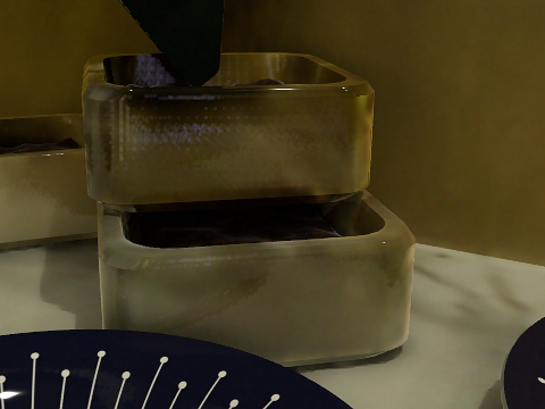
What depth does the camera see the surface at (118, 270) at, in meters? Digits only.
Answer: 0.202
What depth does the camera see the small square container at (154, 123) at, in meters? Digits only.
Answer: 0.225
What depth does the camera see the surface at (500, 244) at, in meters? Digits only.
Answer: 0.308
